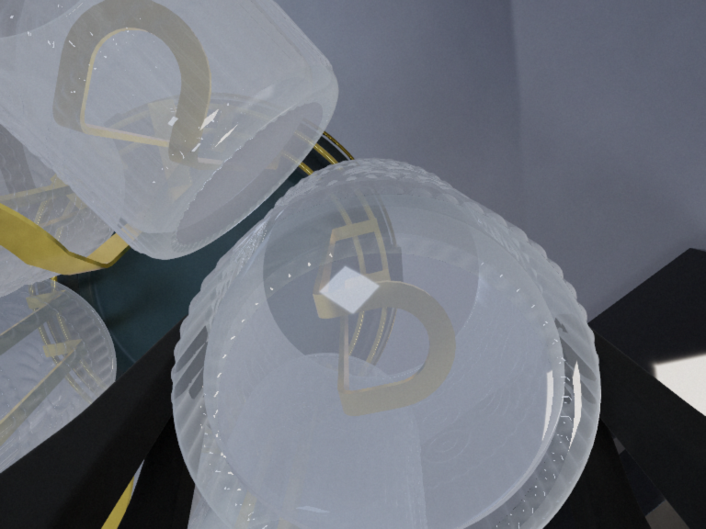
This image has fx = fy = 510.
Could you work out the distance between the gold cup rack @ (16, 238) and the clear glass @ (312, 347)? 94 millimeters
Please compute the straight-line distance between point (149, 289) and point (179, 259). 25 millimeters
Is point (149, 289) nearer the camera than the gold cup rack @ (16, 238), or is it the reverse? the gold cup rack @ (16, 238)
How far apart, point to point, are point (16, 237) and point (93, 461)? 88 millimeters
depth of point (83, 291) 275 millimeters
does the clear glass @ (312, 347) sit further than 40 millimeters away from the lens yep
